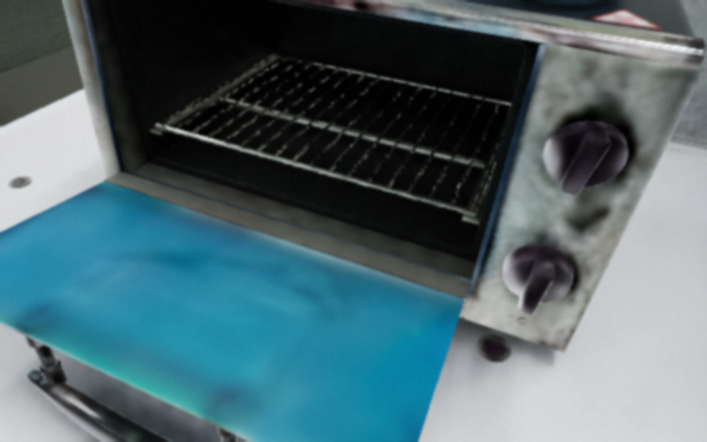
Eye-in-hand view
**Estimate the camera's range to the point at (x=134, y=62). Answer in cm.**
About 36.4 centimeters.

**distance camera the point at (x=546, y=281)
Answer in cm.**
About 25.8 centimeters.

**What's the z-distance of the point at (x=593, y=86) from the camera? Answer in cm.**
About 22.8 centimeters.

**What distance is the point at (x=145, y=387) from the camera at? Answer in cm.**
About 22.3 centimeters.

**What distance is the point at (x=47, y=196) from the camera at? Answer in cm.**
About 43.9 centimeters.

**For this photo, is the point at (x=206, y=326) or the point at (x=329, y=417) closer to the camera?**
The point at (x=329, y=417).

**If you measured straight from the point at (x=546, y=281) to the point at (x=593, y=86) with a ruler, what would you get? Answer in cm.**
About 10.0 centimeters.

